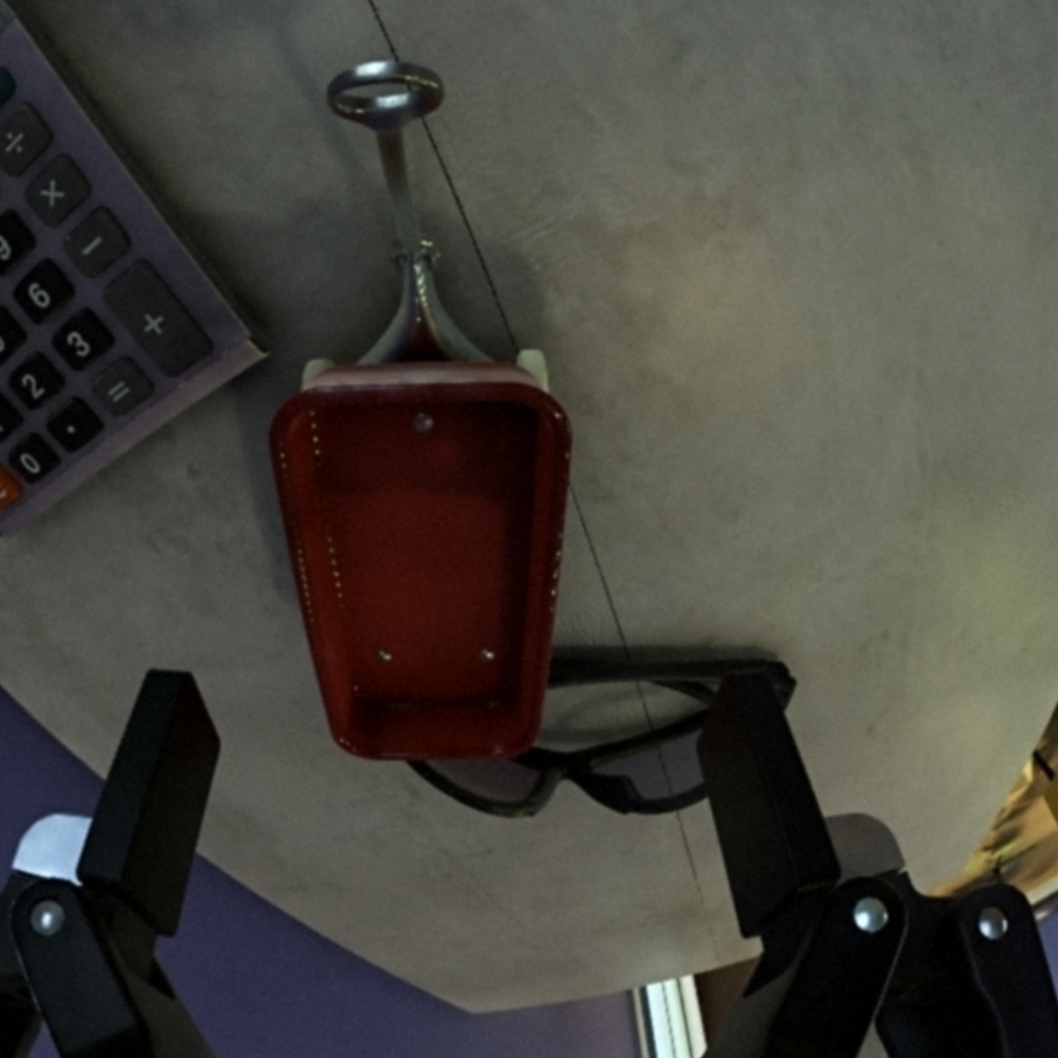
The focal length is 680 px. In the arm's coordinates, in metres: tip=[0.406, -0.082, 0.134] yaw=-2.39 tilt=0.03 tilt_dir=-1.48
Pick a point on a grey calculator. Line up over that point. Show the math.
Grey calculator: pixel (104, 329)
Where the gripper would land: (454, 537)
Error right in the picture ≈ -0.074 m
Error up in the picture ≈ 0.043 m
Picture right, in the arm's axes = (cos(yaw), sin(yaw)) = (cos(-2.39), sin(-2.39)) = (-0.731, -0.683)
Picture up, in the arm's axes = (-sin(yaw), cos(yaw)) = (0.683, -0.731)
Move = error right × picture right + error up × picture up = -0.074 × (-0.731, -0.683) + 0.043 × (0.683, -0.731) = (0.083, 0.019) m
Target = tip + move = (0.406, -0.082) + (0.083, 0.019) = (0.489, -0.063) m
Length of the move = √(0.083² + 0.019²) = 0.085 m
Lined up before the move (within 0.02 m)? 0.085 ≥ 0.02, so no
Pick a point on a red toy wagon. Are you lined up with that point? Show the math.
Red toy wagon: pixel (410, 626)
Where the gripper would land: (454, 537)
Error right in the picture ≈ -0.010 m
Error up in the picture ≈ -0.026 m
Picture right, in the arm's axes = (cos(yaw), sin(yaw)) = (cos(-2.39), sin(-2.39)) = (-0.731, -0.683)
Picture up, in the arm's axes = (-sin(yaw), cos(yaw)) = (0.683, -0.731)
Move = error right × picture right + error up × picture up = -0.010 × (-0.731, -0.683) + (-0.026) × (0.683, -0.731) = (-0.010, 0.026) m
Target = tip + move = (0.406, -0.082) + (-0.010, 0.026) = (0.396, -0.056) m
Length of the move = √((-0.010)² + 0.026²) = 0.028 m
Lined up (within 0.02 m)? 0.028 ≥ 0.02, so no
